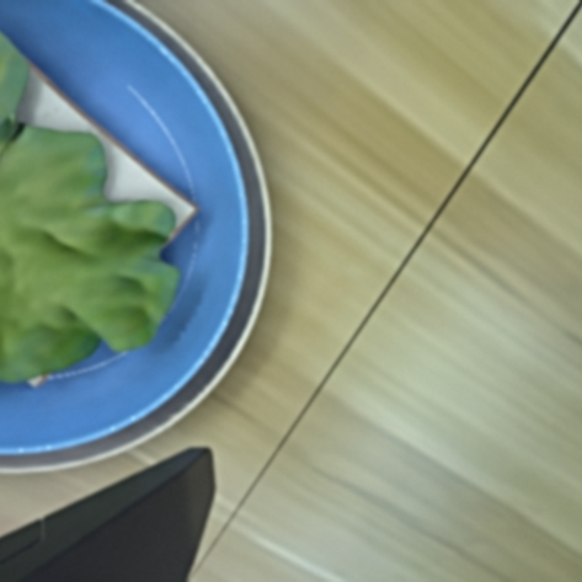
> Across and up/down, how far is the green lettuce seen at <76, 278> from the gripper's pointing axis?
140 millimeters left; 14 millimeters up.
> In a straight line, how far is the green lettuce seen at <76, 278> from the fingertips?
190 millimeters.
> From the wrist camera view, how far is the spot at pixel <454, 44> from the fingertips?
232 millimeters.
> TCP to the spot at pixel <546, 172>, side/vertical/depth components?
75 millimeters right; 58 millimeters up; 203 millimeters forward.
